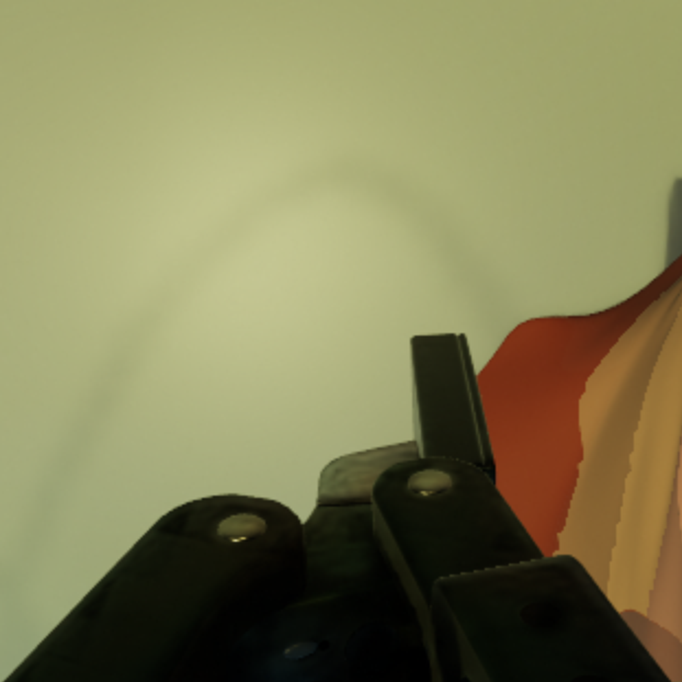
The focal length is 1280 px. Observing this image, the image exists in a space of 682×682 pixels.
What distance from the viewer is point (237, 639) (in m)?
0.112

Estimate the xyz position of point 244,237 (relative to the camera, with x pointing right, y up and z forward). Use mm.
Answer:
(-22, 24, 298)

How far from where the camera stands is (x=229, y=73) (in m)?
0.293

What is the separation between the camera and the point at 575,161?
11.08 inches

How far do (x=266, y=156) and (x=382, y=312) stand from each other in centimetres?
4.5

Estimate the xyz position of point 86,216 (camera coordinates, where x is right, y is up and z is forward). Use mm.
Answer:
(-60, 29, 305)

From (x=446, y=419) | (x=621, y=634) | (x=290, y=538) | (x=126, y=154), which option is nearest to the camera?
(x=621, y=634)

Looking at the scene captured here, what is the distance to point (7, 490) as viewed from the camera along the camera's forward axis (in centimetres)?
32.0

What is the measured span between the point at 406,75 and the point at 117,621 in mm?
200

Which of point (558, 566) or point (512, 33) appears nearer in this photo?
point (558, 566)

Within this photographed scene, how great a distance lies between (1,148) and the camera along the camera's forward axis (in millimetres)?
306

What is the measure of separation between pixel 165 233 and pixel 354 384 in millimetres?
57

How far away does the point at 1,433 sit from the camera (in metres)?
0.318

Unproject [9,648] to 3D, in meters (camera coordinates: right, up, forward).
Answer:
(-0.082, -0.076, 0.327)

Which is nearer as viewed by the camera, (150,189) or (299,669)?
(299,669)

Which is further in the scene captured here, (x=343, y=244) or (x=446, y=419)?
(x=343, y=244)

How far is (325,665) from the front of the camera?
0.392ft

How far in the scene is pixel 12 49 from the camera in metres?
0.301

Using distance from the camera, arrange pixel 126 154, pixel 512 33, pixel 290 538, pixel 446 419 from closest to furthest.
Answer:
pixel 290 538, pixel 446 419, pixel 512 33, pixel 126 154

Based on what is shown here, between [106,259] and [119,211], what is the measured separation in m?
0.012

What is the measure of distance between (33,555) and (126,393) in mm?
48

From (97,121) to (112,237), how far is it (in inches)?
1.07

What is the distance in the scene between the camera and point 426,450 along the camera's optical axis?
0.443 feet
